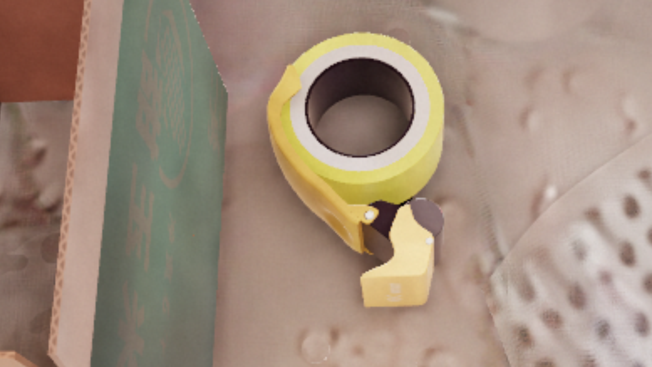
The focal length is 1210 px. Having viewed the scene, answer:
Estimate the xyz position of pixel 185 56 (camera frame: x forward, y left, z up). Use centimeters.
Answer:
(69.5, 8.0, 7.3)

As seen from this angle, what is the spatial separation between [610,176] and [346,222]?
0.184 m

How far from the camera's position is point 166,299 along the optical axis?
64.4 cm

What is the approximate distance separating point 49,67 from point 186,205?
0.163 metres

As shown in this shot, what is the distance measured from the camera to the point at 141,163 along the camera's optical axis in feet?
1.951

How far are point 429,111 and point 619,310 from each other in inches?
6.86

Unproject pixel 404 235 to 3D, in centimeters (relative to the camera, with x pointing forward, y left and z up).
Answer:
(72.9, -4.7, -3.1)

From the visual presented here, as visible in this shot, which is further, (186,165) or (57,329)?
(186,165)

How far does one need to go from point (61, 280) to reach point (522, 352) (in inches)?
15.44

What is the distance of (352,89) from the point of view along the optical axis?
2.699 ft

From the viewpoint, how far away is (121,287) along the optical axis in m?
0.556

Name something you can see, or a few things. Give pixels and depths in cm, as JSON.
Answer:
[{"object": "yellow tape dispenser", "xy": [384, 227], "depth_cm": 73.6}]

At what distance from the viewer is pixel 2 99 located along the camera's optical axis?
83.8cm

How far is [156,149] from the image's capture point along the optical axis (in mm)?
625

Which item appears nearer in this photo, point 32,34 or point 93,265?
point 93,265

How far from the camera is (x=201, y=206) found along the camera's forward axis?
737 millimetres

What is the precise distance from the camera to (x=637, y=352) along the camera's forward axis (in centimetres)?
75.2

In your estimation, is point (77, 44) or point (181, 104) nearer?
point (181, 104)
